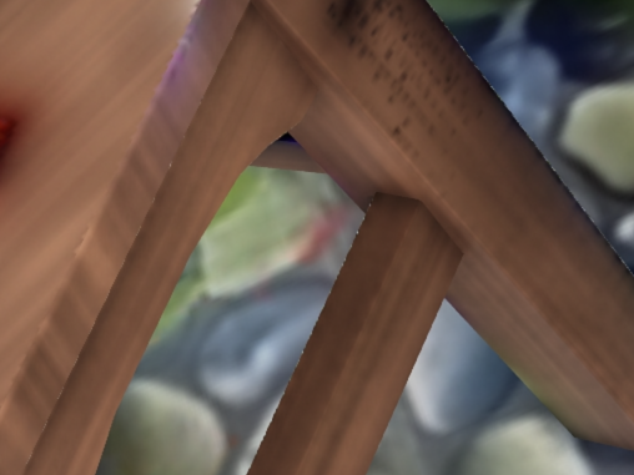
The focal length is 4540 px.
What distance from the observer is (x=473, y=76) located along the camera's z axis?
1115mm

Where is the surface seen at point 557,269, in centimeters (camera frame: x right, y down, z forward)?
(6.1, 0.8, 115.9)

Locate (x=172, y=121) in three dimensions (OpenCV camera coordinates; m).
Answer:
(-0.032, -0.026, 1.019)

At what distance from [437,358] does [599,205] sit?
0.064 metres

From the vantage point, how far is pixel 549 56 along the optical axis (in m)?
1.330

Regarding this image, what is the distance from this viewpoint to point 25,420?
981 mm

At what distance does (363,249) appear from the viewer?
1.119m

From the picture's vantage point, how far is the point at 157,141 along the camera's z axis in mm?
1015

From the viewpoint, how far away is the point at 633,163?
4.237 ft

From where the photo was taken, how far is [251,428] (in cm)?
128.6

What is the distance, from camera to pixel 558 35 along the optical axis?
133.4cm

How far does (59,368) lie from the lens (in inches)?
38.98

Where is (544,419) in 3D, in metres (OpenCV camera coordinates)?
(0.063, 0.050, 1.247)

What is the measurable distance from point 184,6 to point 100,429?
0.319 feet
